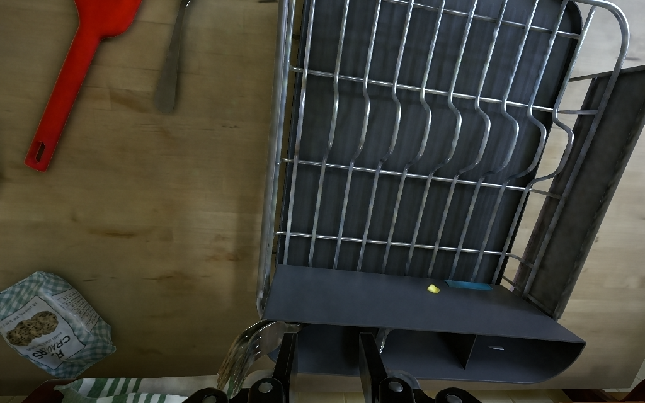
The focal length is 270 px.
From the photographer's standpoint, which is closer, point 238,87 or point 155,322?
point 238,87

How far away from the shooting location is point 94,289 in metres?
0.368

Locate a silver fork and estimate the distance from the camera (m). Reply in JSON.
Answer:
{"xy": [273, 337], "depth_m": 0.223}

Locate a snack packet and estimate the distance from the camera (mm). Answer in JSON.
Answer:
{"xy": [64, 346], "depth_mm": 335}

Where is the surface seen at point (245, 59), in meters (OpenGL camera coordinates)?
(-0.087, 0.160, -0.305)

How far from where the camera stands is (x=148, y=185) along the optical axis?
336 mm

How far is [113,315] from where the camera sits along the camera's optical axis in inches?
15.00

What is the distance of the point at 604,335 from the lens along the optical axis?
1.522 feet

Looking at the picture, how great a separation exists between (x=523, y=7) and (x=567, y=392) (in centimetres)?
69.0

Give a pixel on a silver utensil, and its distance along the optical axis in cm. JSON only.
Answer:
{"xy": [171, 67], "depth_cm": 29.4}

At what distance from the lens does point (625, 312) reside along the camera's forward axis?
453 mm

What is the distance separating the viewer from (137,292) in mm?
374

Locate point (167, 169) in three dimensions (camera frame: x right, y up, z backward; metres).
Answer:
(-0.190, 0.040, -0.332)

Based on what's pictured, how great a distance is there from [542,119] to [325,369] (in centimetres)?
36.6

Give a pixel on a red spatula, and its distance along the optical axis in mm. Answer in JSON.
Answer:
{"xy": [121, 16], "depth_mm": 280}

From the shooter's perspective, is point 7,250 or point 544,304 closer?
point 544,304

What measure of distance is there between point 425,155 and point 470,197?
0.271 feet

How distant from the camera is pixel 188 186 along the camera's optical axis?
1.116 ft

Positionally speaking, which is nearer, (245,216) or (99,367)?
(245,216)

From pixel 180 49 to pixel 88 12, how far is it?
0.087 metres

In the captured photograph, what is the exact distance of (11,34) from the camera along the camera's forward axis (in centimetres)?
28.2

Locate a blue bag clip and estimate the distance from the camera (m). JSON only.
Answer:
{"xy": [477, 285], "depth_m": 0.338}
